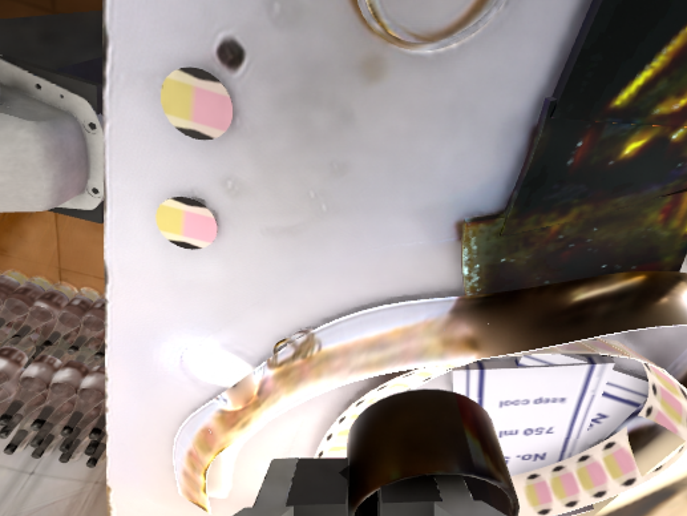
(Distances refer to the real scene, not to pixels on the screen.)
Kindly provide the distance between point (670, 293) and point (374, 508). Tell me briefly.
Answer:
Approximately 14.0 cm.
I want to know how far the yellow pink disc near (184, 99) is from point (487, 283). Tell me briefly.
Answer:
About 12.9 cm, straight-line.
In the actual world, point (586, 229) is how far from point (601, 133)? Tell me briefly.
Answer:
Just about 3.7 cm.
In terms of distance from the camera, does point (487, 283) exceed point (374, 508)?
Answer:
Yes.
Can you tell me which is farther away, point (670, 293) or point (601, 133)? Tell me briefly.
Answer:
Point (670, 293), by depth.
How far from the camera would you say the yellow pink disc near (184, 99) is? Tell me briefly.
Answer:
13.3 cm.
Find which of point (274, 488) and point (586, 229) lies farther from the camera. Tell me briefly.
Answer:
Point (586, 229), I'd say.
How far from the camera would you say point (493, 236) is? Tell me briefly.
Answer:
I'd say 15.3 cm.
